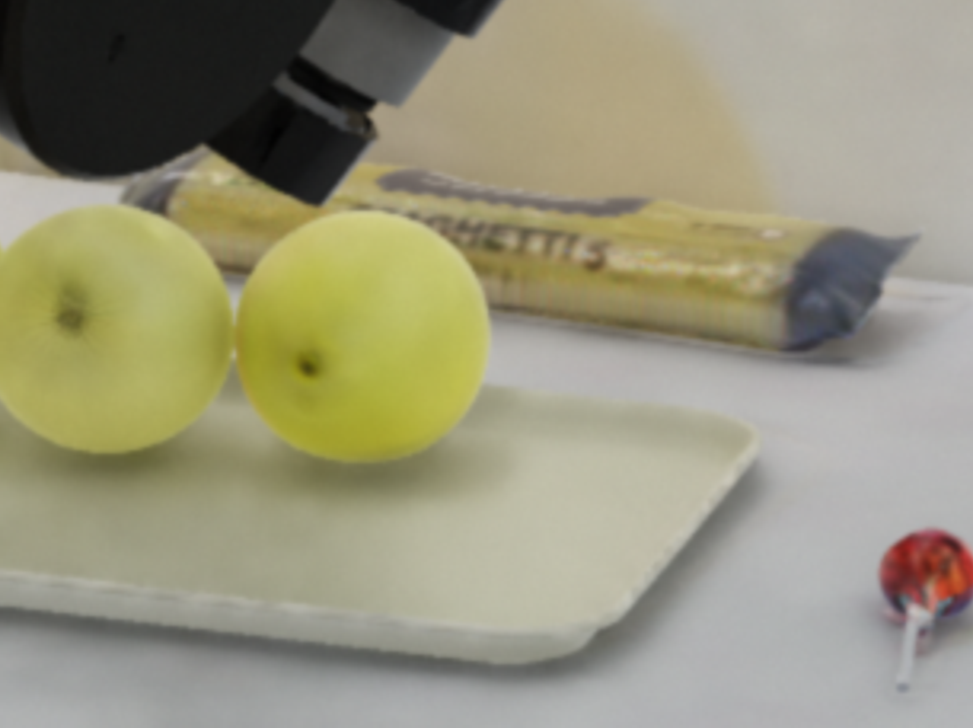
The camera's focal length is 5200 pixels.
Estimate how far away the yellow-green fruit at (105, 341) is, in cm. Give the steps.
Real size ≈ 7.2 cm
Endpoints: (105, 204), (105, 452)
Size in the image = 452 - 204 = 248 px
Distance from the camera = focal length × real size / size in the image = 5200 × 7.2 / 248 = 151.0 cm
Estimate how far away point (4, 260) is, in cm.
150.9
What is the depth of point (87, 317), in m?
1.494
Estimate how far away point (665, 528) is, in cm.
146.5
